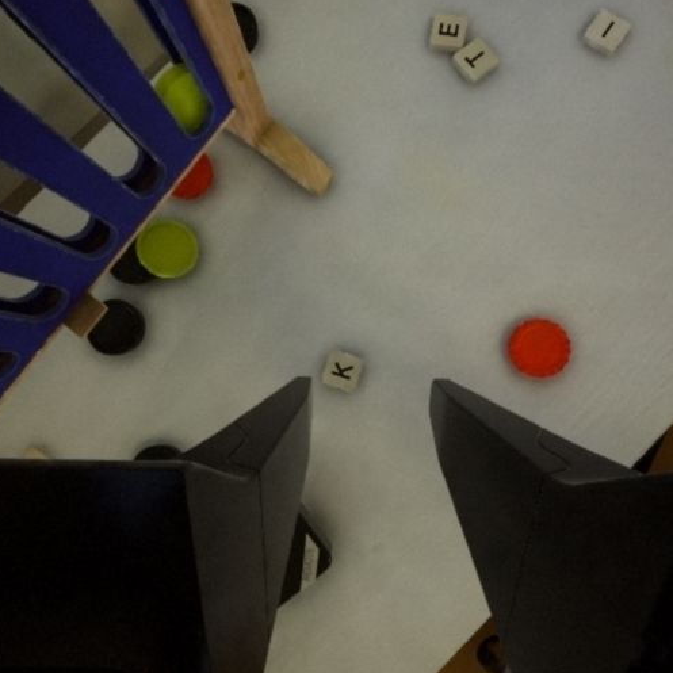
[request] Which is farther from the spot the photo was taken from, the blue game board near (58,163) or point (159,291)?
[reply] Point (159,291)
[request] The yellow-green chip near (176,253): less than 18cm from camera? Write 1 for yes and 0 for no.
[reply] 0
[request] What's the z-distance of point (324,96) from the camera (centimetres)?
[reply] 25.2cm
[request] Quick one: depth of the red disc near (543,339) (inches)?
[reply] 8.9in
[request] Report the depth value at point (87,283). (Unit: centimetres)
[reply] 19.4cm
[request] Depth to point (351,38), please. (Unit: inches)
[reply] 10.0in
